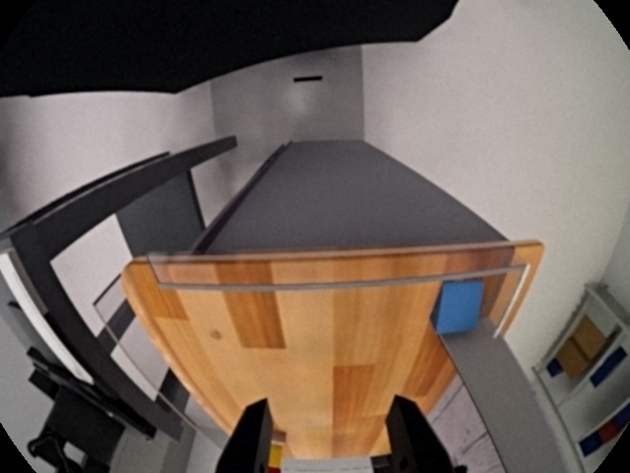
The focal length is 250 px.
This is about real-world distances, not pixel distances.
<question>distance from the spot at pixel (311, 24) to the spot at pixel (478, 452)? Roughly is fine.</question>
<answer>Approximately 27 in.</answer>
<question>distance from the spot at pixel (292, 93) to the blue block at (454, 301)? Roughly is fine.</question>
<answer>Approximately 29 in.</answer>
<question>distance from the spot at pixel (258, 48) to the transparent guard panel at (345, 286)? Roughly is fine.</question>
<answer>Approximately 25 in.</answer>
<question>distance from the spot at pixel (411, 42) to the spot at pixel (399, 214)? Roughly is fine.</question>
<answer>Approximately 29 in.</answer>
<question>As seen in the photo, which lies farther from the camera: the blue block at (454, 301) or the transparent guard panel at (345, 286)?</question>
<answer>The blue block.</answer>
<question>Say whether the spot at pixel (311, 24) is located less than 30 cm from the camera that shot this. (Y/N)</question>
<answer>N.</answer>
